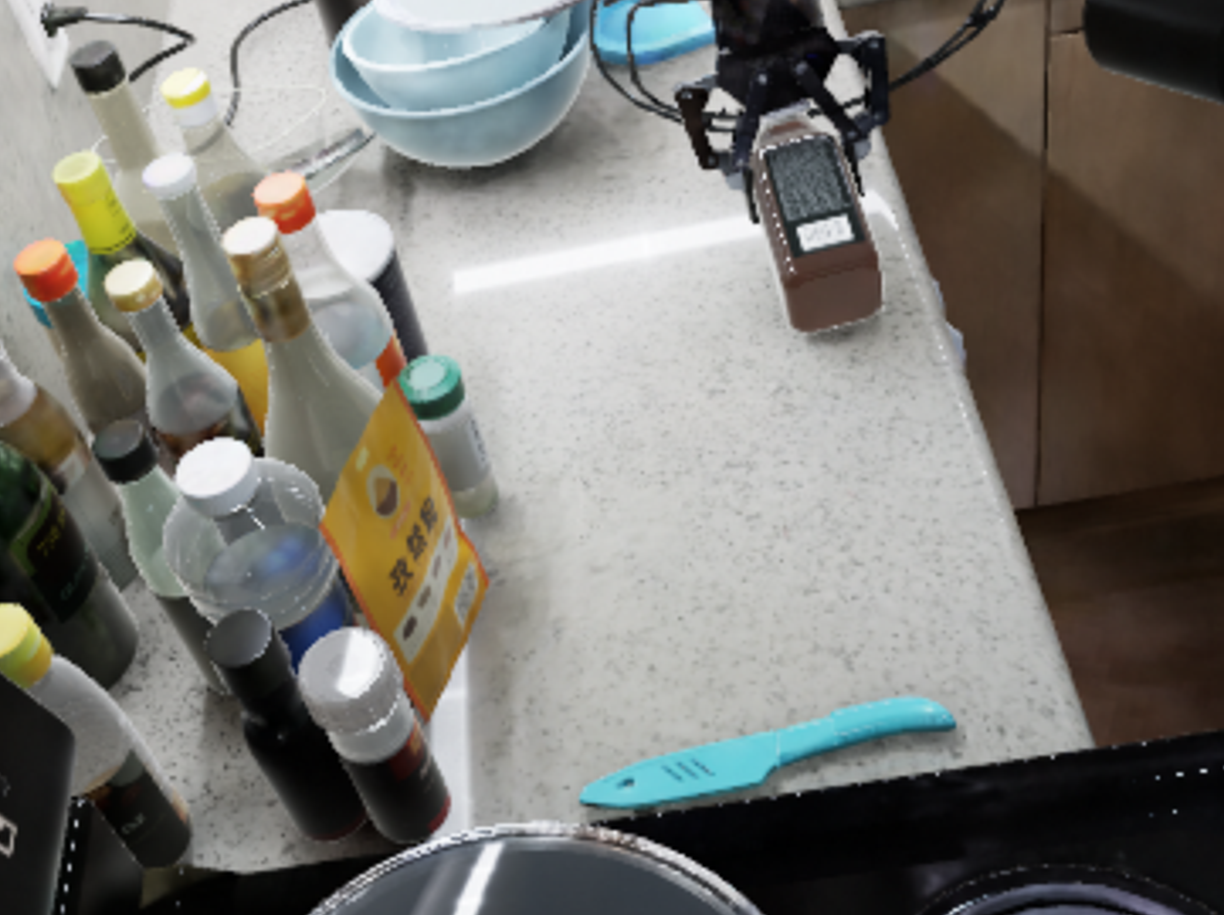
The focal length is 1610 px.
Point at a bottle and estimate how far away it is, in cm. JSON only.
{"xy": [822, 225], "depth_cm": 103.0}
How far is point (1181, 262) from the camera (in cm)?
160.8
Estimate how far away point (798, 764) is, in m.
0.853
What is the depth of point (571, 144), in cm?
128.2
